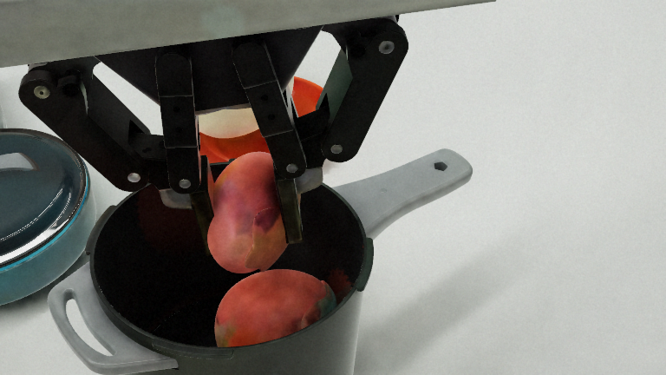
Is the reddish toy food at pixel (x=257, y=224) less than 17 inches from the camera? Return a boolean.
True
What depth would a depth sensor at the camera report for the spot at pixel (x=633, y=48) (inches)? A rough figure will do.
23 inches
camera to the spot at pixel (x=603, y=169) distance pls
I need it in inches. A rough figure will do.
20 inches
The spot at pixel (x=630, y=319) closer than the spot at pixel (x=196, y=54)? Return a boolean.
False
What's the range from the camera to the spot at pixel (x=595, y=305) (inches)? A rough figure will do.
17 inches
